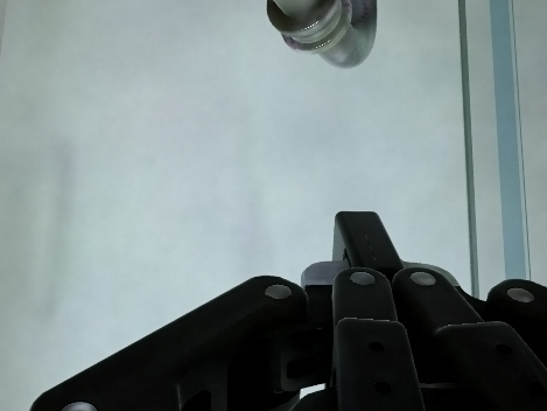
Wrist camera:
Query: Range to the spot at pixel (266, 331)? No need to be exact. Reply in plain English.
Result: Roughly 4 inches.
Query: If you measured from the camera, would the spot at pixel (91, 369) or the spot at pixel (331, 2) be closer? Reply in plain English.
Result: The spot at pixel (91, 369).
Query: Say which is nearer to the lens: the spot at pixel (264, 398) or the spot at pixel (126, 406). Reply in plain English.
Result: It's the spot at pixel (126, 406).
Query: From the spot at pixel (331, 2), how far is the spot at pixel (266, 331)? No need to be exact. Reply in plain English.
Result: Close to 6 inches.
